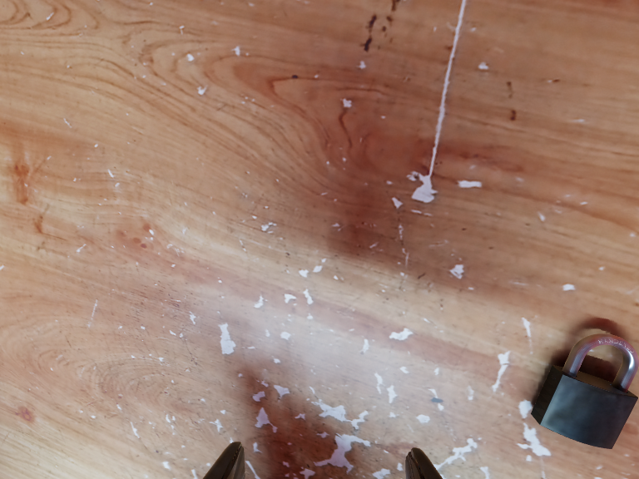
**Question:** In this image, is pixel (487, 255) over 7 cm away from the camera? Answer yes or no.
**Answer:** yes

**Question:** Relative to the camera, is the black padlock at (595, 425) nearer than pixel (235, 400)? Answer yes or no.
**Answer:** yes

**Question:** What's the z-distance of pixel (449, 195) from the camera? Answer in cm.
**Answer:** 12.9 cm

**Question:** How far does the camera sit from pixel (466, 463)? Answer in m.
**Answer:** 0.145 m

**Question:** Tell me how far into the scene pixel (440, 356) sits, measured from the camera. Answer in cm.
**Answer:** 13.9 cm

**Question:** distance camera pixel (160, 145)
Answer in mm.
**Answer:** 149 mm

